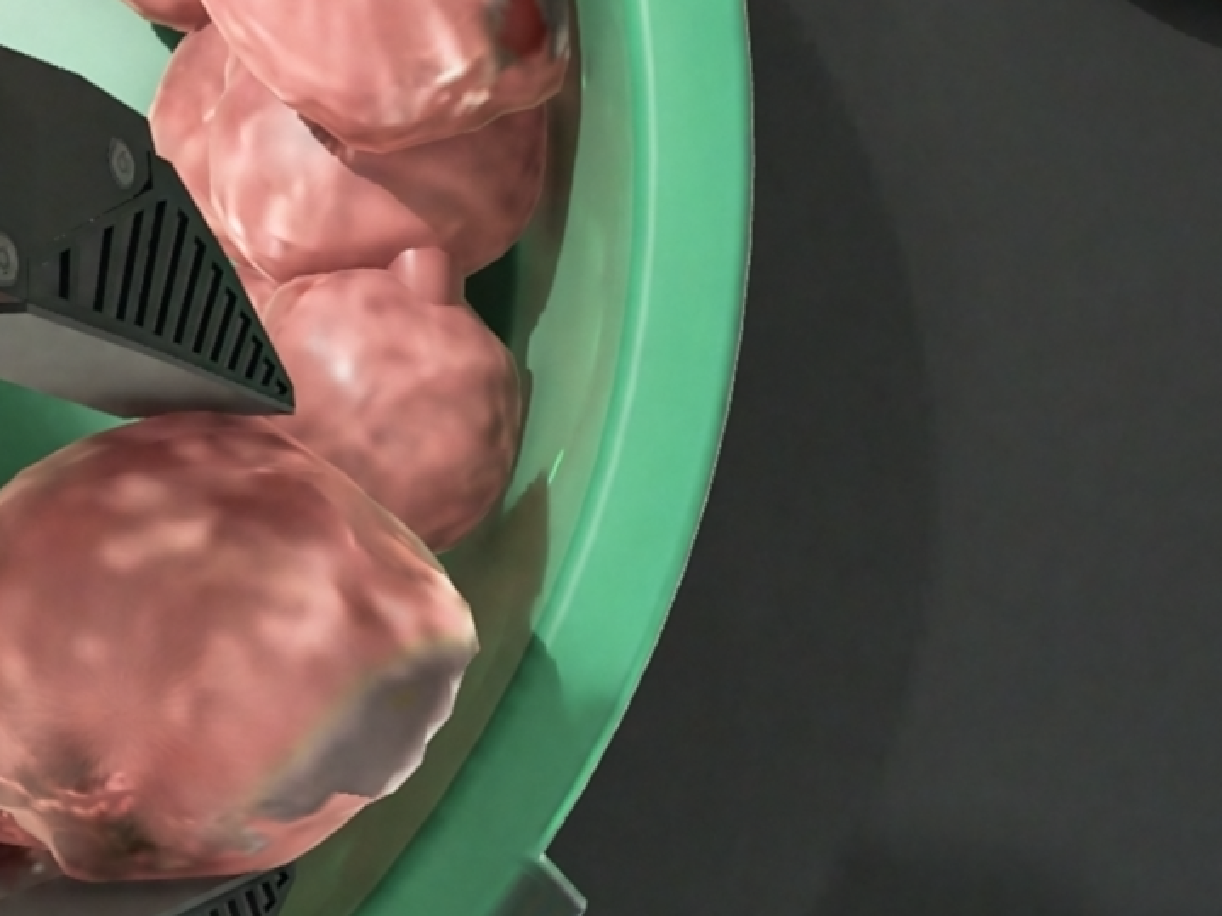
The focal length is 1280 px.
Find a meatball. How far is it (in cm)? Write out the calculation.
Location: (214, 556)
Endpoints: (3, 487), (357, 810)
Size in the image = √((357 − 3)² + (810 − 487)²) = 479 px
True size ≈ 6.1 cm
Distance = focal length × true size ÷ size in the image = 1280 × 6.1 ÷ 479 = 16.3 cm
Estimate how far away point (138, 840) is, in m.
0.17
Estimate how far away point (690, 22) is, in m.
0.21
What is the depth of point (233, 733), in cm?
15.8
